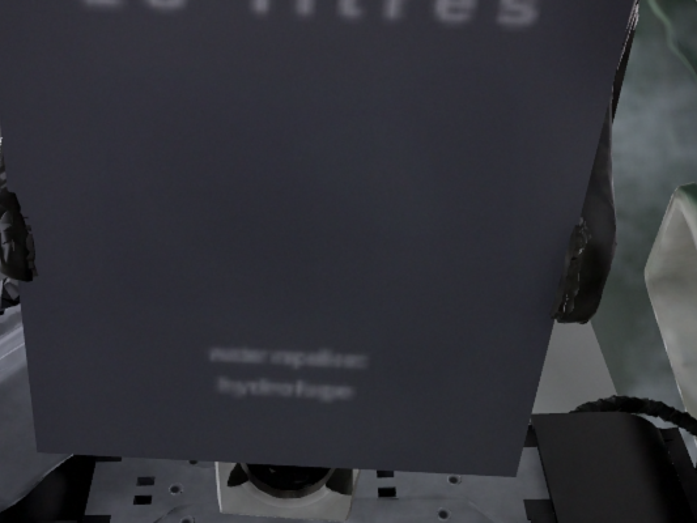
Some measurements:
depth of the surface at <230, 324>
5.1 in
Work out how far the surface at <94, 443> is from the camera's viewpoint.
5.5 in
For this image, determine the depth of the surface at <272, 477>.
8.5 in
